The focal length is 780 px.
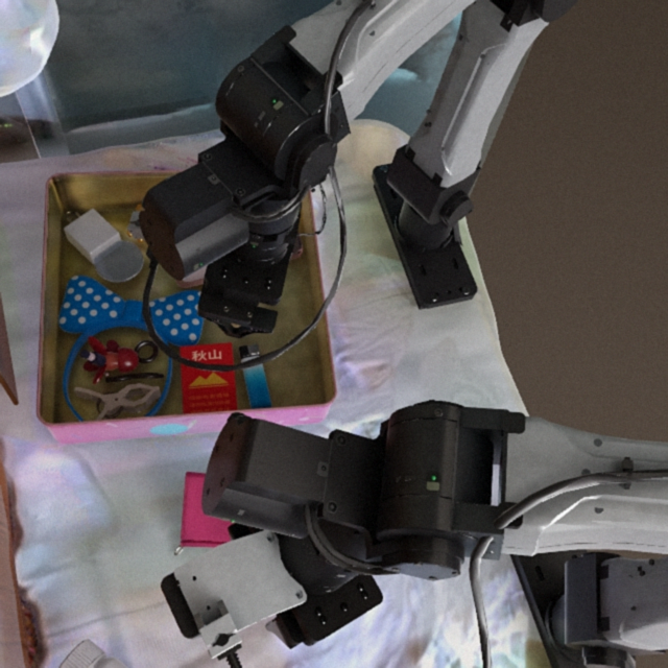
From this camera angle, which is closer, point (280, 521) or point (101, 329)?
point (280, 521)

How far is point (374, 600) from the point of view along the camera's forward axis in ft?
1.76

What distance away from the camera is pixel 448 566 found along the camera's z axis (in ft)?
1.26

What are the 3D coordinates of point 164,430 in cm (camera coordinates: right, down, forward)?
(-17.2, 9.8, 79.6)

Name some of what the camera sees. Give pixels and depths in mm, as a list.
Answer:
- blue polka-dot bow headband [86,300]: 853 mm
- grey plastic clip [121,404]: 801 mm

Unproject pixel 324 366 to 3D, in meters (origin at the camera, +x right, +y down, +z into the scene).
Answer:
(-0.011, 0.035, 0.846)

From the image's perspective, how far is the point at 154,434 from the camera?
804 millimetres

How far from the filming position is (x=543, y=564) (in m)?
0.77

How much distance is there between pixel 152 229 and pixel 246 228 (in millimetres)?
67

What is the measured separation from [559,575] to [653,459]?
425 millimetres

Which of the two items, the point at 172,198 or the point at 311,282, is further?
the point at 311,282

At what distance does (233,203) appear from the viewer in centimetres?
55.1

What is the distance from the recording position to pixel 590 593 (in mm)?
622

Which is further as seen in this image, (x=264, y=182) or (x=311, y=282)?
(x=311, y=282)

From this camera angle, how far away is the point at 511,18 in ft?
2.02

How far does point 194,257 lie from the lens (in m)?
0.55

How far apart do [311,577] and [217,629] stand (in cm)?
7.0

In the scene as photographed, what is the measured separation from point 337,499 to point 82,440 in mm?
453
